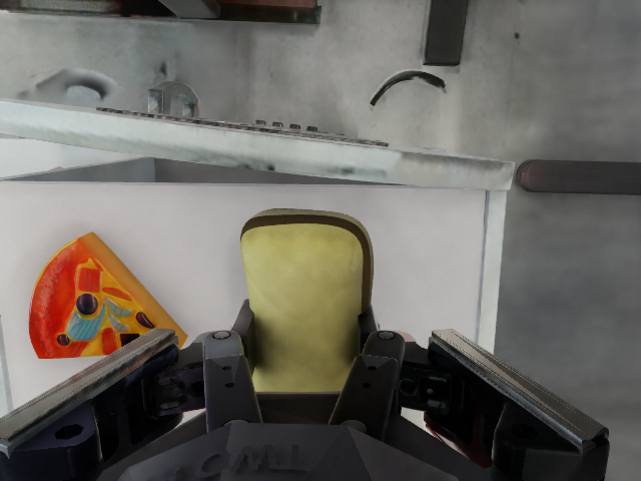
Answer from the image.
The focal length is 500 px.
Quick one: depth of the spot at 494,174? (Unit: cm) Just the number.
=> 21.7
Which is closer to where the photo was taken from, the spot at 174,143 or the spot at 91,340?
=> spot at 174,143
Depth estimate for the white panel at pixel 463,169, please. (Unit: cm) Just the number.
=> 20.6
What's the distance from my viewpoint to the spot at 48,335? (Unit: cm) Just the number.
=> 23.1
how far away is the spot at 324,214 from the camera in this shot
(Unit: cm) Just the number.
=> 19.0
Work out how far the spot at 478,366 is from the camera's viewpoint. (Unit: cm) Just the number.
=> 13.5
